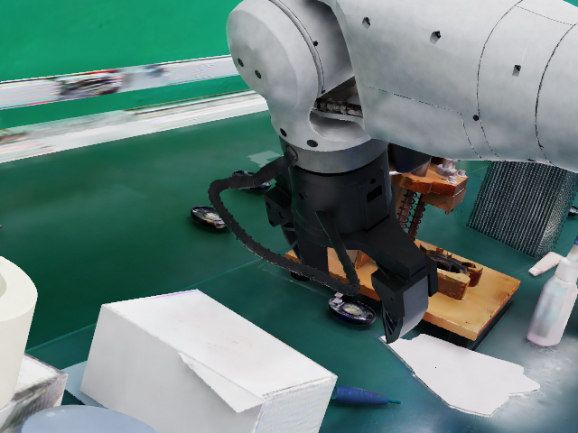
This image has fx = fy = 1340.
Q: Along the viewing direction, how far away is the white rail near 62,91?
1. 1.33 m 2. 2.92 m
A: 1
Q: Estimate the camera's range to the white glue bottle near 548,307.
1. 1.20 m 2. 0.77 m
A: 1
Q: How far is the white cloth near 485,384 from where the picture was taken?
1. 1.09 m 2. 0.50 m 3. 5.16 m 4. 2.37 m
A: 1
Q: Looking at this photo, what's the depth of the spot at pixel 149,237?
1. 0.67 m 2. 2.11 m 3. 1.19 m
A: 3
